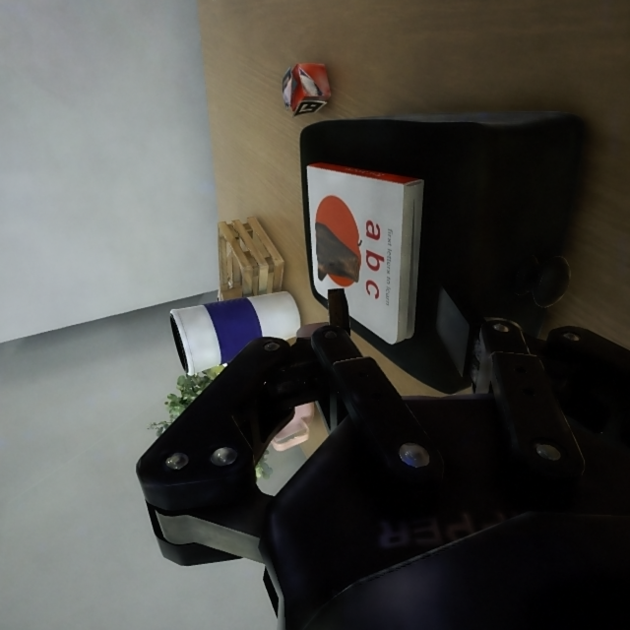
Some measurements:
| the book near (368, 228) to the wooden crate near (255, 262) straight line | 34.6 cm. |
| distance camera to the book near (368, 228) | 22.0 cm. |
| distance camera to the small red block near (302, 80) | 34.4 cm. |
